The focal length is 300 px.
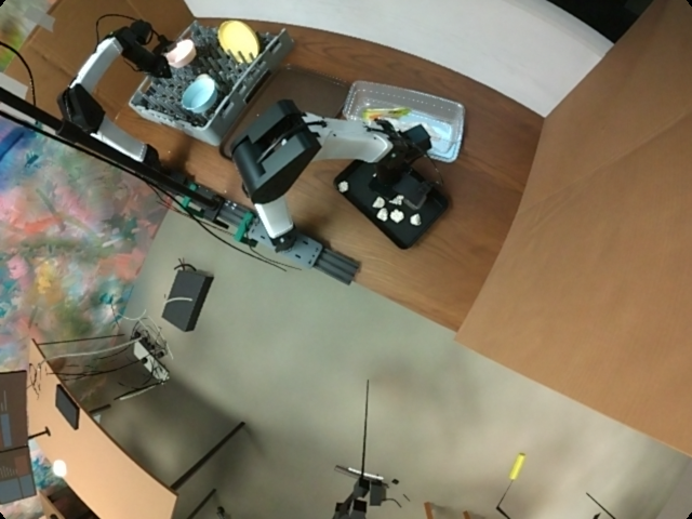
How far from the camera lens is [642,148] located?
263 millimetres

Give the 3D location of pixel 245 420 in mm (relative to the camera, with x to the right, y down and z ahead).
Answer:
(-586, 940, 1485)

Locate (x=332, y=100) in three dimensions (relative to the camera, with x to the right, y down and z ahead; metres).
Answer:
(-0.042, -0.499, 0.831)

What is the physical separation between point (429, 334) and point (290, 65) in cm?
137.1

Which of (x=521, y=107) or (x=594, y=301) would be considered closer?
(x=594, y=301)

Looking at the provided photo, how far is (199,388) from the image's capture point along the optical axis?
5.014 feet

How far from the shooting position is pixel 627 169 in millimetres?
297

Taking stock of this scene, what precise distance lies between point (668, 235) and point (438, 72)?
87.1 cm

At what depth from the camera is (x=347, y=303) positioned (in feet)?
4.965

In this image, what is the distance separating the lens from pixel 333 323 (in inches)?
59.35

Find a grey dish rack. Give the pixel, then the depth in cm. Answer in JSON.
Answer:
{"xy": [249, 83], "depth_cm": 80.5}

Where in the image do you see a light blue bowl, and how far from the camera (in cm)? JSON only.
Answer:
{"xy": [200, 100], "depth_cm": 77.5}

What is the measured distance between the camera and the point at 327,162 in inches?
31.93

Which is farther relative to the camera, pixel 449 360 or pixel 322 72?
pixel 449 360

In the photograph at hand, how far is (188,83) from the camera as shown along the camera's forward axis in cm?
84.1

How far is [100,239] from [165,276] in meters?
0.505

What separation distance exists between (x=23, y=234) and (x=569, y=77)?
2106 mm

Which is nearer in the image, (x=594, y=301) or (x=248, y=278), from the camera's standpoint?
(x=594, y=301)

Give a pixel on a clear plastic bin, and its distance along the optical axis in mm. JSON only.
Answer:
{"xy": [434, 109], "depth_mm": 747}

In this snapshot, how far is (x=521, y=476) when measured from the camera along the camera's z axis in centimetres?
128.7

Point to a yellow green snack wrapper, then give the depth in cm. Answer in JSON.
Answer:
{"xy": [401, 111], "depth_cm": 79.9}
